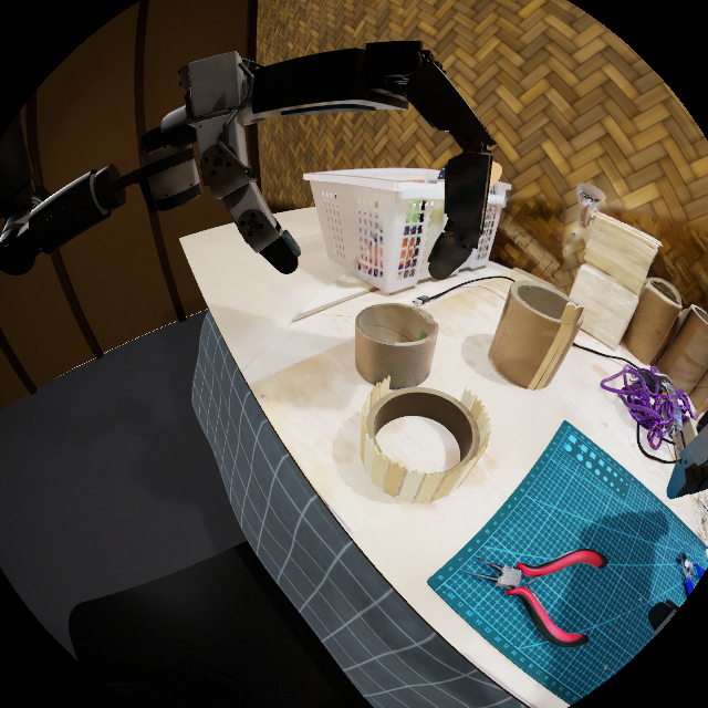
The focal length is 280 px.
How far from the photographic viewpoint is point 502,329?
0.288 meters

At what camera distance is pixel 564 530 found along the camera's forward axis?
0.510 feet

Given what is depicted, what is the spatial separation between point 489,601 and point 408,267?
44.4cm

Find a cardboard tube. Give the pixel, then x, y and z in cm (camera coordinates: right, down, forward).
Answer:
(514, 352), at (17.4, -0.2, 27.4)

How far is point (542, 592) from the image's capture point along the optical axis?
0.121m

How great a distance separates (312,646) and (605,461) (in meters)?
0.506

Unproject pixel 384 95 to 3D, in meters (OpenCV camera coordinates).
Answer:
(0.020, -0.166, 0.129)

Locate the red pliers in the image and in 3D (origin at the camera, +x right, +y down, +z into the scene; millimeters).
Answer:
[527, 597], at (116, 163, 115)

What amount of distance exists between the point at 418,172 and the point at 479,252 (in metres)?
0.268

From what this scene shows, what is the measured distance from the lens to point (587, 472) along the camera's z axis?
19.2cm

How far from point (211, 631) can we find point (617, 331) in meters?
0.871

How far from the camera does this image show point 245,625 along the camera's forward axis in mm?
306

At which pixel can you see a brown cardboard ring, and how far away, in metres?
[417,402], 0.249 metres

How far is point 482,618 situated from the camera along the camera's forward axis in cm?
11.6

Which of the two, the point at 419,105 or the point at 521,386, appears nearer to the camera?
the point at 419,105

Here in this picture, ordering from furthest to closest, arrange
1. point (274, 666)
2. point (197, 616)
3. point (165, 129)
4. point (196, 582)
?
point (196, 582) > point (197, 616) > point (274, 666) > point (165, 129)

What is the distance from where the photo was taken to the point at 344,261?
53.3cm

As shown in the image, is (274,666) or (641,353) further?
(641,353)

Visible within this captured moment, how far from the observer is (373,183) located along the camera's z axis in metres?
0.339

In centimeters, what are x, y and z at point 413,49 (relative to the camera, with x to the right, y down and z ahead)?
(3.0, -15.6, 8.3)

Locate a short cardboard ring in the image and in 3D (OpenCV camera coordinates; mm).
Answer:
(394,352), at (37, -2, 260)
